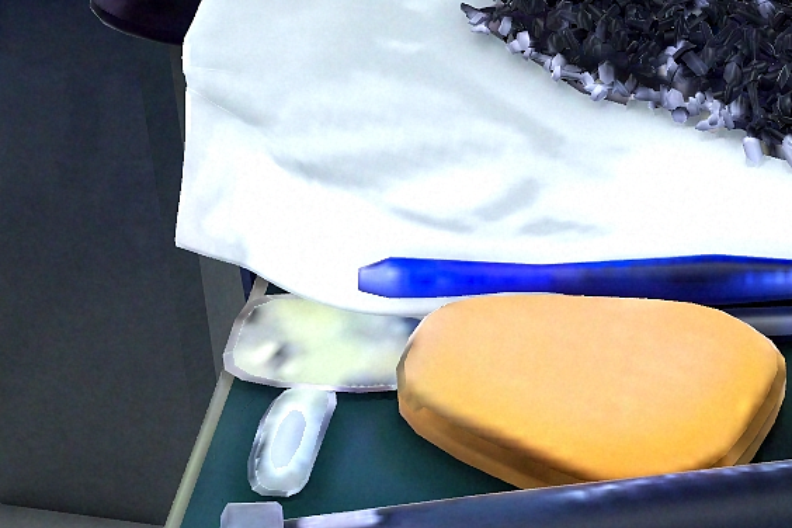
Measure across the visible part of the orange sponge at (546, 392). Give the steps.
Physical size ~ 8.4 cm
Opposite edges: (397, 392), (784, 392)
Apparent size = 784 - 397 = 387 px
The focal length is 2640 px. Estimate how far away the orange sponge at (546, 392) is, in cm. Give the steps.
Depth = focal length * physical size / apparent size = 2640 * 8.4 / 387 = 57.3 cm
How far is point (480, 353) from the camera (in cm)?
58.3
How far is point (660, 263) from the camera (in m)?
0.600
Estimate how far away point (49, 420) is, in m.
1.193
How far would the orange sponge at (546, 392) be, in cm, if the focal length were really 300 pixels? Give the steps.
Depth = focal length * physical size / apparent size = 300 * 8.4 / 387 = 6.5 cm
